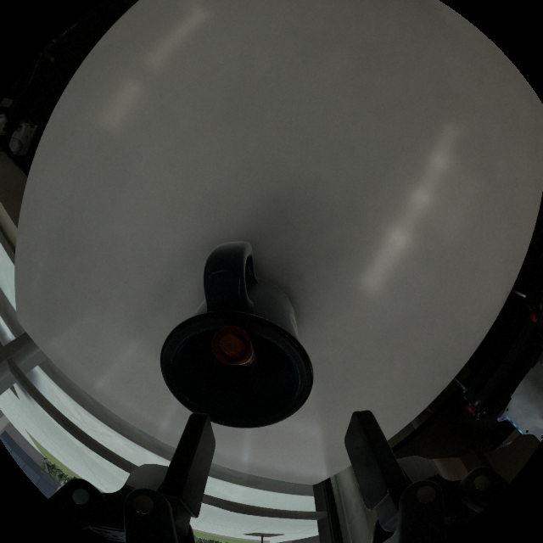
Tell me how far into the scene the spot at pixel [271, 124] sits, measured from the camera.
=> ~17.2 centimeters.
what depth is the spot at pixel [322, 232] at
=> ~19.7 centimeters.
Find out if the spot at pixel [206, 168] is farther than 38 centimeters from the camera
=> Nope.
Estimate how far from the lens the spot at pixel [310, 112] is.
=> ~16.9 centimeters.
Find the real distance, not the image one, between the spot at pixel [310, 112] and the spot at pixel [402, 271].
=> ~18.7 centimeters.
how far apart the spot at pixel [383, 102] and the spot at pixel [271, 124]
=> ~12.6 centimeters.
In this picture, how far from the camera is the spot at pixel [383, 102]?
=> ~16.1 centimeters.
